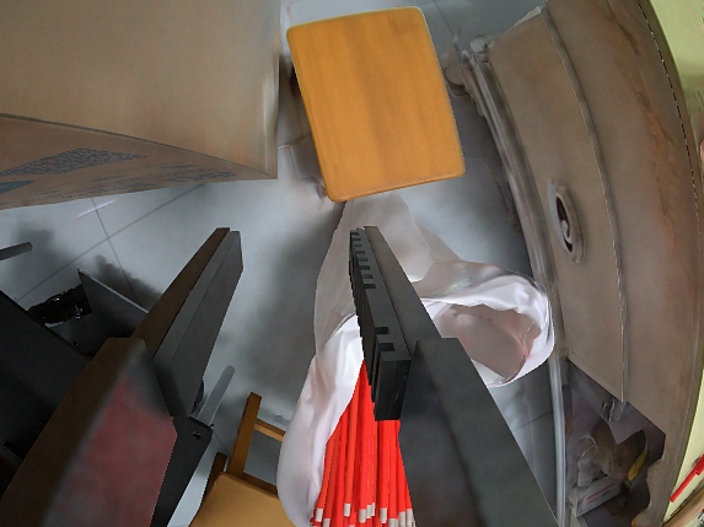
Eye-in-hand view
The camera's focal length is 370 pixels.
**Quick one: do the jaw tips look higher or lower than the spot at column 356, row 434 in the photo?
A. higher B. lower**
A. higher

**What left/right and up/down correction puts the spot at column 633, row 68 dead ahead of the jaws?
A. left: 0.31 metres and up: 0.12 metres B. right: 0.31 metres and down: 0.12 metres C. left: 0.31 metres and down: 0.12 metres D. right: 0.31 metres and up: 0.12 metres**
D. right: 0.31 metres and up: 0.12 metres

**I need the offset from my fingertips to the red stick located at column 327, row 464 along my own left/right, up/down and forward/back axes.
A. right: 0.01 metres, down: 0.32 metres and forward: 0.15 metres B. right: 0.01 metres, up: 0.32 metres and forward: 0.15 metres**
A. right: 0.01 metres, down: 0.32 metres and forward: 0.15 metres

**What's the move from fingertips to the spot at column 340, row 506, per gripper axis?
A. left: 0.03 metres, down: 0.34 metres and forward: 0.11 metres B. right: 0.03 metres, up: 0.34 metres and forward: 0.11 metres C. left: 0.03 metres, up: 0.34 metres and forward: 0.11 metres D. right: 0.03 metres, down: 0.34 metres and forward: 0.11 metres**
D. right: 0.03 metres, down: 0.34 metres and forward: 0.11 metres

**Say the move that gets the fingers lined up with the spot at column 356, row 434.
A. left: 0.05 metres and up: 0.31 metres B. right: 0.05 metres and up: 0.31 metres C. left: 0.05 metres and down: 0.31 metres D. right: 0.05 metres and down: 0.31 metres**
D. right: 0.05 metres and down: 0.31 metres

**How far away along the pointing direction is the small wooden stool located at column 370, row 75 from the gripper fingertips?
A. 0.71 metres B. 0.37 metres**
B. 0.37 metres

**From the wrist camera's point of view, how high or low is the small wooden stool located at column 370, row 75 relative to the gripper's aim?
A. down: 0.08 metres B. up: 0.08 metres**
B. up: 0.08 metres

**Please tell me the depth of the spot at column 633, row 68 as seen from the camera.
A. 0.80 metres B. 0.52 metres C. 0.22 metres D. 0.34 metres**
C. 0.22 metres

